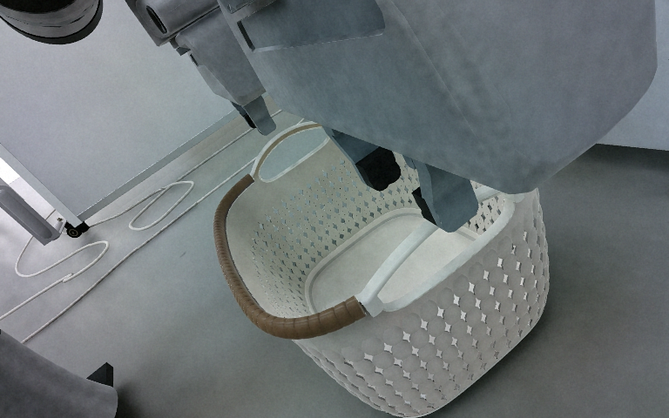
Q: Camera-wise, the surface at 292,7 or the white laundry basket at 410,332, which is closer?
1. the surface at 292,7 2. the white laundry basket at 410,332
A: 1
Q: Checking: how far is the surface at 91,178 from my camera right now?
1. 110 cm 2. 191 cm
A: 1
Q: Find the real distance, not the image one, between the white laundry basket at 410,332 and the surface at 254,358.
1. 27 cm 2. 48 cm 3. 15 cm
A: 1
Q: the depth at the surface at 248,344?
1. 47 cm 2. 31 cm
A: 1
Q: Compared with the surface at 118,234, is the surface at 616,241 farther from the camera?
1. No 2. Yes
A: 1
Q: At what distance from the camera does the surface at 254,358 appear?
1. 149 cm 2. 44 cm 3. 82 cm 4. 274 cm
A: 2
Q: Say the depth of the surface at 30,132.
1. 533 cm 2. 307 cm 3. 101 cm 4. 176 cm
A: 3
